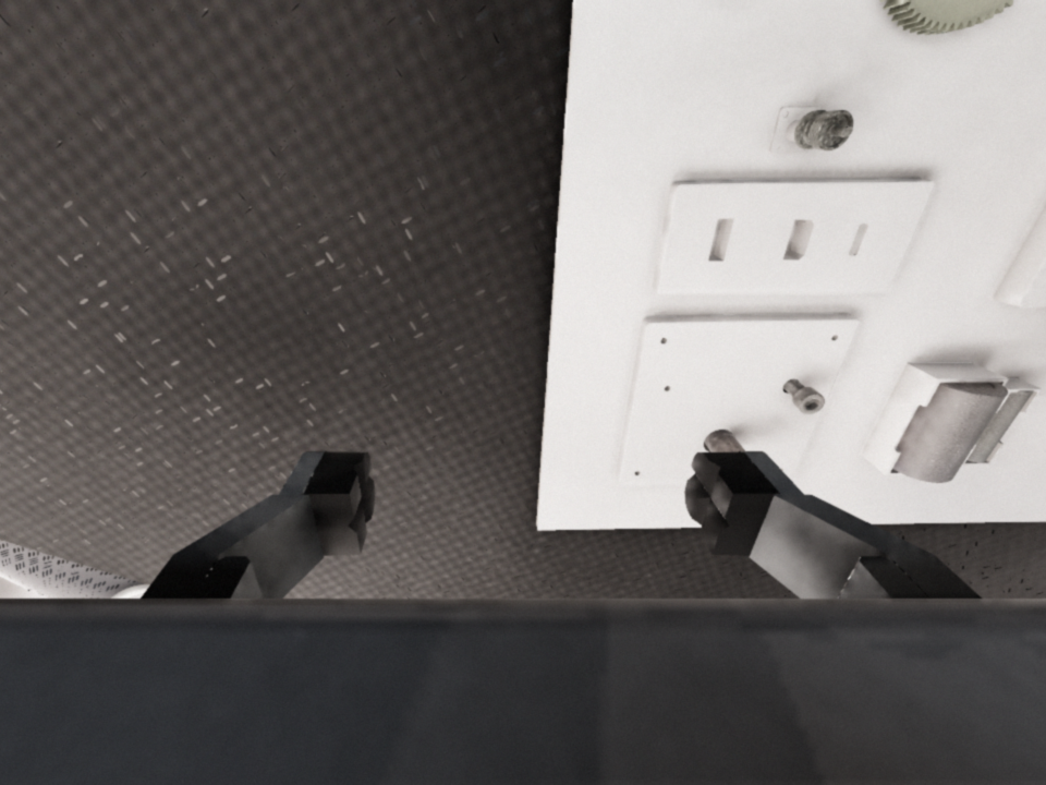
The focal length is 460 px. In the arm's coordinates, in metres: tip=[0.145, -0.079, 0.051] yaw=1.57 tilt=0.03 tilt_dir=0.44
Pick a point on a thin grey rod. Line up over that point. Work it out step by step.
Thin grey rod: pixel (1012, 406)
Going straight down, the gripper lands at: (501, 289)
Offset right in the image ≈ 0.289 m
Offset up in the image ≈ -0.062 m
Image right, in the arm's axes = (cos(yaw), sin(yaw)) = (cos(1.57), sin(1.57)) = (0.001, 1.000)
Image up, in the arm's axes = (-sin(yaw), cos(yaw)) = (-1.000, 0.001)
Move = offset right * image right + offset up * image up = 0.289 * (0.001, 1.000) + (-0.062) * (-1.000, 0.001) = (0.062, 0.289) m
New position = tip + move = (0.145, -0.079) + (0.062, 0.289) = (0.207, 0.210) m
Length of the move = sqrt(0.062^2 + 0.289^2) = 0.296 m
Lined up to begin with (within 0.02 m)? 0.296 >= 0.02, so no
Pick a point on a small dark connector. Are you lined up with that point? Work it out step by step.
Small dark connector: pixel (818, 129)
Going straight down, the gripper lands at: (501, 289)
Offset right in the image ≈ 0.120 m
Offset up in the image ≈ 0.073 m
Image right, in the arm's axes = (cos(yaw), sin(yaw)) = (cos(1.57), sin(1.57)) = (0.001, 1.000)
Image up, in the arm's axes = (-sin(yaw), cos(yaw)) = (-1.000, 0.001)
Move = offset right * image right + offset up * image up = 0.120 * (0.001, 1.000) + 0.073 * (-1.000, 0.001) = (-0.073, 0.120) m
New position = tip + move = (0.145, -0.079) + (-0.073, 0.120) = (0.072, 0.041) m
Length of the move = sqrt((-0.073)^2 + 0.120^2) = 0.140 m
Lined up (within 0.02 m)? 0.140 >= 0.02, so no
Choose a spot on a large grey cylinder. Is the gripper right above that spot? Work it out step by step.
Large grey cylinder: pixel (965, 411)
Going straight down, the gripper lands at: (501, 289)
Offset right in the image ≈ 0.242 m
Offset up in the image ≈ -0.055 m
Image right, in the arm's axes = (cos(yaw), sin(yaw)) = (cos(1.57), sin(1.57)) = (0.001, 1.000)
Image up, in the arm's axes = (-sin(yaw), cos(yaw)) = (-1.000, 0.001)
Move = offset right * image right + offset up * image up = 0.242 * (0.001, 1.000) + (-0.055) * (-1.000, 0.001) = (0.055, 0.242) m
New position = tip + move = (0.145, -0.079) + (0.055, 0.242) = (0.200, 0.163) m
Length of the move = sqrt(0.055^2 + 0.242^2) = 0.248 m
Lined up (within 0.02 m)? 0.248 >= 0.02, so no
